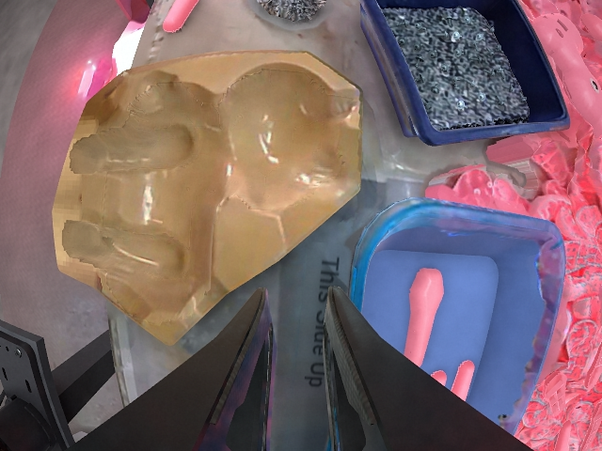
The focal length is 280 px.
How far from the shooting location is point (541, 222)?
0.466ft

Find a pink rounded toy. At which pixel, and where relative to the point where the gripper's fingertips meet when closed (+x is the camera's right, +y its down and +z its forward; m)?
(579, 79), offset (0.264, -0.165, 0.048)

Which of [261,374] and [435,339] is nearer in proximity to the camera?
[261,374]

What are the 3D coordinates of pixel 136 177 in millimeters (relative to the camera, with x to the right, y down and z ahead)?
(-103, -30, 154)

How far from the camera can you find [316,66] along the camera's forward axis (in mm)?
148

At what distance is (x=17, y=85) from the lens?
2.365 ft

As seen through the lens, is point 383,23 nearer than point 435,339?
Yes

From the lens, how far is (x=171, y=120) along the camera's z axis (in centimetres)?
15.7

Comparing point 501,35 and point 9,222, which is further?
point 9,222

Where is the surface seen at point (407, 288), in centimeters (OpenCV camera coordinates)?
(7.9, 4.7, 19.3)

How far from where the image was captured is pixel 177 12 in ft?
0.525

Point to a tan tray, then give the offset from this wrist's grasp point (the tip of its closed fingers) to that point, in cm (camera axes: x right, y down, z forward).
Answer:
(216, 200), offset (-4.6, -4.1, 5.9)

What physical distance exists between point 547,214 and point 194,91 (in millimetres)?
292

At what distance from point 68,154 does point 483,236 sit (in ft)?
0.895

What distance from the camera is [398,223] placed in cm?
12.9

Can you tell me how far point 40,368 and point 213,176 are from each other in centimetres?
24.4

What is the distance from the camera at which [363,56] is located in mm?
189

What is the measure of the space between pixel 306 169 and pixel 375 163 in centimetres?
5.7

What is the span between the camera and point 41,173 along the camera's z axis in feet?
2.517
